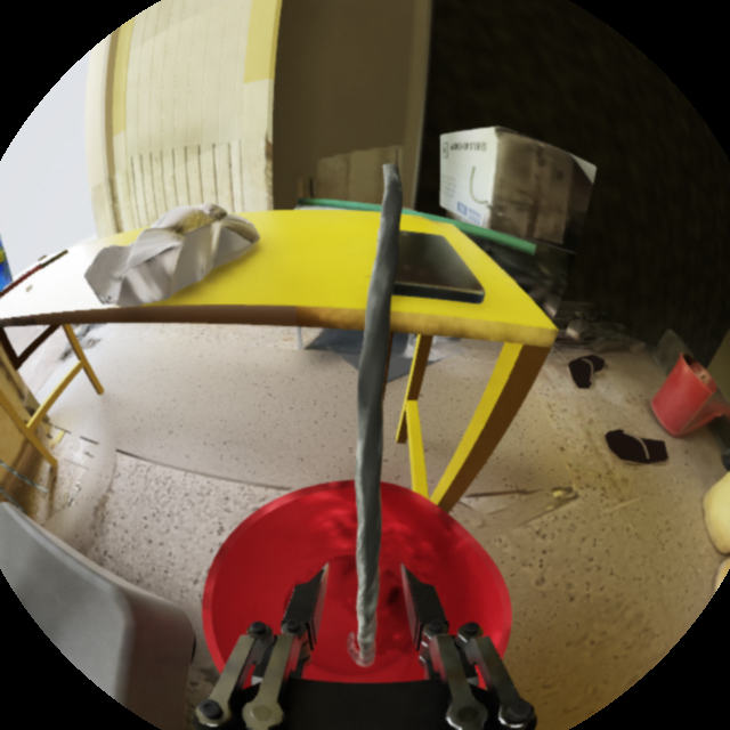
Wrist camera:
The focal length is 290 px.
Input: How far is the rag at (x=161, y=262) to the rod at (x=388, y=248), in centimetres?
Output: 13.5 centimetres
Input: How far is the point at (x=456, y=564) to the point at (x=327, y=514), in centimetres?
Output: Somewhere around 18.6 centimetres.
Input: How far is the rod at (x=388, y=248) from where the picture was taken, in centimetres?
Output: About 15.2 centimetres.
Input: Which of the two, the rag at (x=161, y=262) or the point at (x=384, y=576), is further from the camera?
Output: The point at (x=384, y=576) is the more distant one.
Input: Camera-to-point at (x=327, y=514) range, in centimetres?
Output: The point at (x=327, y=514) sits about 35.6 centimetres away.
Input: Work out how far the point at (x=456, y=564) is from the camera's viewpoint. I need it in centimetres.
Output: Roughly 29.5 centimetres from the viewpoint.
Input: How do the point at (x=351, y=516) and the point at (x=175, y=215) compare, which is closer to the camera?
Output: Closer: the point at (x=175, y=215)
